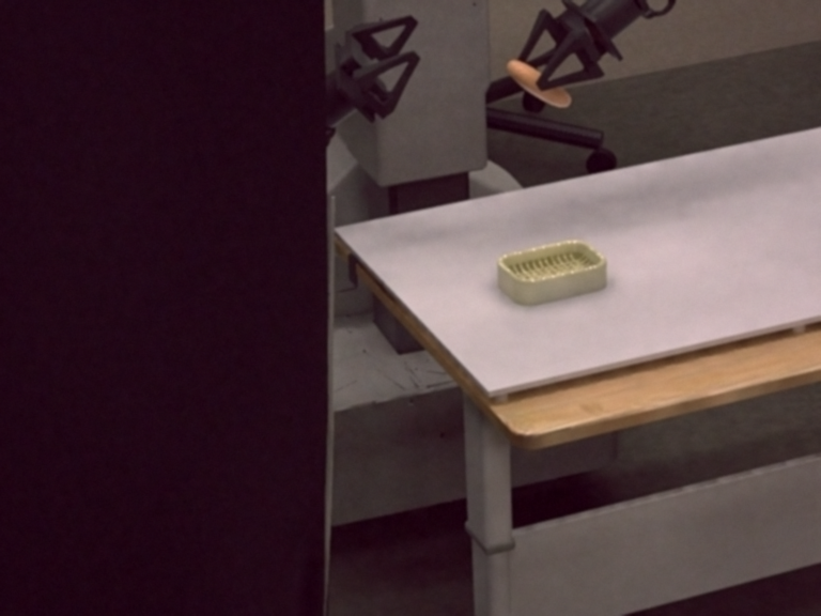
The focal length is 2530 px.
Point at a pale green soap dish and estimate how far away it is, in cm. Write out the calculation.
Position in the image: (545, 277)
Edge pixels: (497, 285), (607, 260)
Span in the image = sqrt((607 - 497)^2 + (285 - 260)^2) = 113 px
Physical span: about 13.6 cm
Depth = focal length * physical span / span in the image = 2530 * 13.6 / 113 = 304.5 cm
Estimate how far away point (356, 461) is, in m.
3.602
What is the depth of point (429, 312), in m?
3.032
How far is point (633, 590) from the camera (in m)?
3.175
